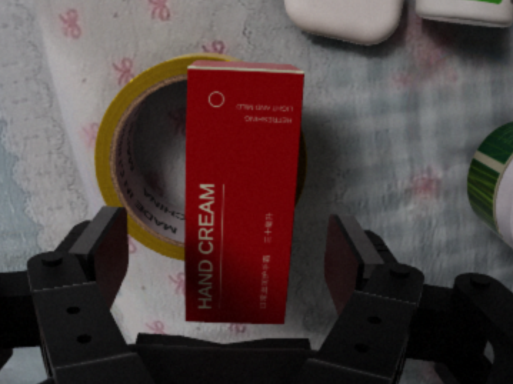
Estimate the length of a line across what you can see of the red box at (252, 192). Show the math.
True span ≈ 3.9 cm
Edge pixels: (186, 191), (295, 194)
Apparent span = √((295 − 186)² + (194 − 191)²) = 109 px
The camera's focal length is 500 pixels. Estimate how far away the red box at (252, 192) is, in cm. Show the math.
Depth = focal length × true span ÷ apparent span = 500 × 3.9 ÷ 109 = 17.9 cm
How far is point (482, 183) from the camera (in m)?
0.241
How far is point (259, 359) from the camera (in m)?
0.078
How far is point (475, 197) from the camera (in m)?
0.251
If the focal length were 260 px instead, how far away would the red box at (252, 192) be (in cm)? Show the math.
Depth = focal length × true span ÷ apparent span = 260 × 3.9 ÷ 109 = 9.3 cm
